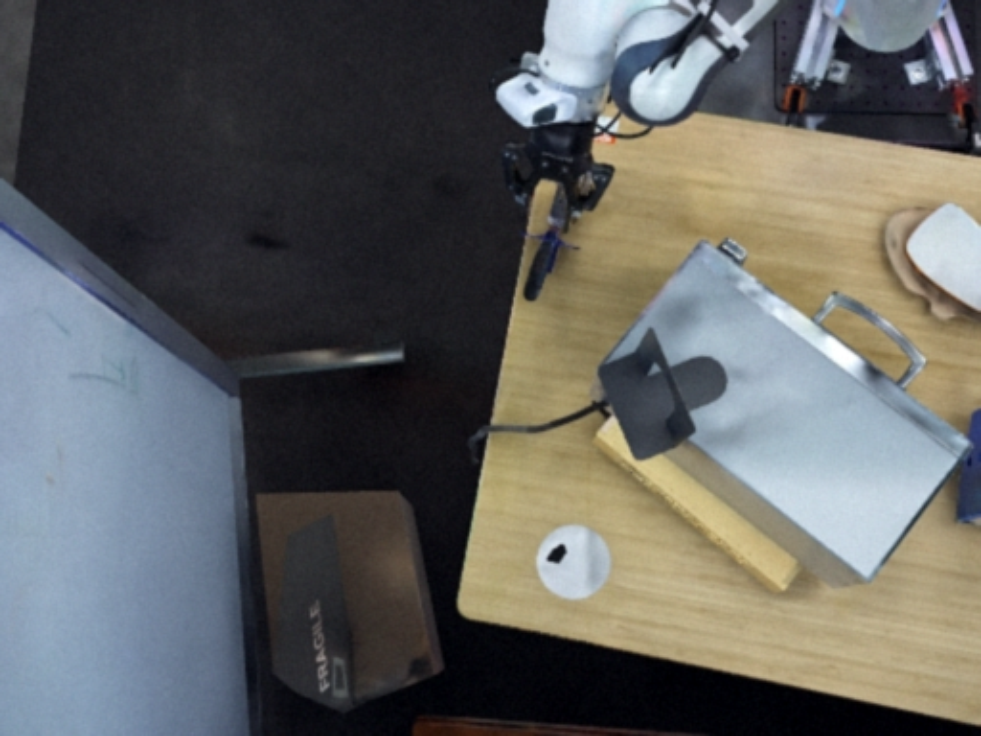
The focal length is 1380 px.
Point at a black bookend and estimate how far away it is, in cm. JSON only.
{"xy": [658, 426], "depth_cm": 155.1}
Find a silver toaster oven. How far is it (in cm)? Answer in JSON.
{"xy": [765, 457], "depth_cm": 154.6}
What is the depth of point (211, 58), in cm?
292.5
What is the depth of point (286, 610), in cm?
237.9
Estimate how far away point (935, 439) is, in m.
1.548
